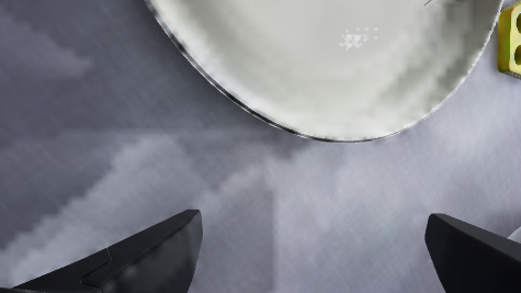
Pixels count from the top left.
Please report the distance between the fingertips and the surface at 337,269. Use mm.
90 mm
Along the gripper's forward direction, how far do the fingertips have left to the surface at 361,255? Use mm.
70 mm
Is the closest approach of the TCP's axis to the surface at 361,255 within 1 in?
No
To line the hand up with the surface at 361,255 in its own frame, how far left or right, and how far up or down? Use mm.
35 mm right; 59 mm down
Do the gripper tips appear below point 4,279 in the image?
No
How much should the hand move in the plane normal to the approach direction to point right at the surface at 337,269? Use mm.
20 mm right; 63 mm down
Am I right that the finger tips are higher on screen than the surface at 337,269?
Yes
